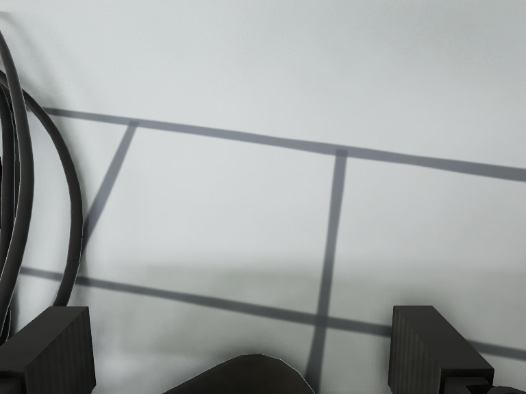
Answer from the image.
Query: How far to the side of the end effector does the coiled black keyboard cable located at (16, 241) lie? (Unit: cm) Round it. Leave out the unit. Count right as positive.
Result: -5
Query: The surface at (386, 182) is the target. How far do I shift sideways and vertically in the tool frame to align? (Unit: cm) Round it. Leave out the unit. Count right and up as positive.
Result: [4, 3]
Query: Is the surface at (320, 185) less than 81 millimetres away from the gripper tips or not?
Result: yep
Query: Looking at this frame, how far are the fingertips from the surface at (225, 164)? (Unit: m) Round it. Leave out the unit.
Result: 0.06
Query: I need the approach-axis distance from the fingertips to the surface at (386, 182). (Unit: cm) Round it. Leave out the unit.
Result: 4
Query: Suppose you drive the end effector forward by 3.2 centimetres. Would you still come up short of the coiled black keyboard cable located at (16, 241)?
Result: nope
